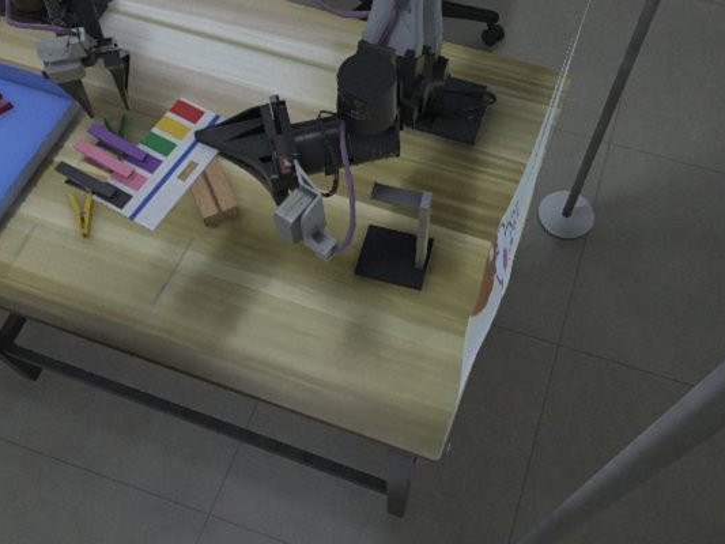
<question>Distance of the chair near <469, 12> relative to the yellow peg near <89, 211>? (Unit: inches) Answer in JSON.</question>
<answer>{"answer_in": 53.8}</answer>
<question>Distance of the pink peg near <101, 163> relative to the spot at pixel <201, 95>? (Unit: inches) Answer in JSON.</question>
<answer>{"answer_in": 14.2}</answer>
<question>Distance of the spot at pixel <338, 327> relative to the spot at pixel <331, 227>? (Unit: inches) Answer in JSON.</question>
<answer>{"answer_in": 5.7}</answer>
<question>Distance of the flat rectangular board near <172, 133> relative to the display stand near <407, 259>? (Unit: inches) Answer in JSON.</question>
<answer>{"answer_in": 13.3}</answer>
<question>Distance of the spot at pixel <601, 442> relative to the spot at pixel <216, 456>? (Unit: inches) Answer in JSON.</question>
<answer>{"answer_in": 32.6}</answer>
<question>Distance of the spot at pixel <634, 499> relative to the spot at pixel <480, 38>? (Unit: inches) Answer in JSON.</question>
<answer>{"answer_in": 51.3}</answer>
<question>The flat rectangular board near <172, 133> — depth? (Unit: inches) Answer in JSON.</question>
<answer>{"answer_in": 32.6}</answer>
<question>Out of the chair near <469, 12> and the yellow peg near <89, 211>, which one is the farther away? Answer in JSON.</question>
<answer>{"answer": "chair"}</answer>
